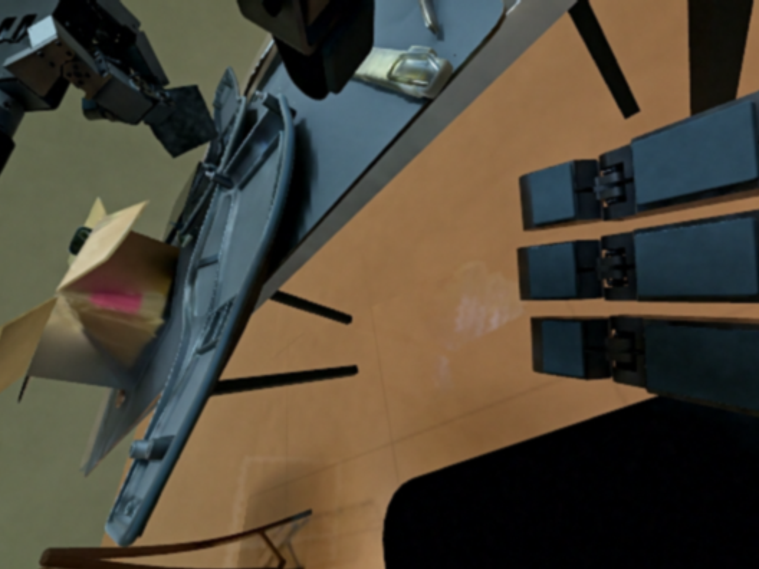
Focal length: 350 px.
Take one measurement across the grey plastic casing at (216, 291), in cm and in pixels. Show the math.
Actual span ≈ 27.2 cm
Edge pixels: (156, 505), (273, 94)
Apparent span = sqrt((273 - 156)^2 + (505 - 94)^2) = 427 px
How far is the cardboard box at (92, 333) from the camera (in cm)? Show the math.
Actual span ≈ 14.3 cm
Edge pixels: (47, 298), (143, 372)
Apparent span = sqrt((143 - 47)^2 + (372 - 298)^2) = 121 px
Distance from the camera = focal length * actual span / apparent span = 350 * 14.3 / 121 = 41.4 cm
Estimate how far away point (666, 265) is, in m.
0.115
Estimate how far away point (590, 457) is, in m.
0.331
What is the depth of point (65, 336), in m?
0.402
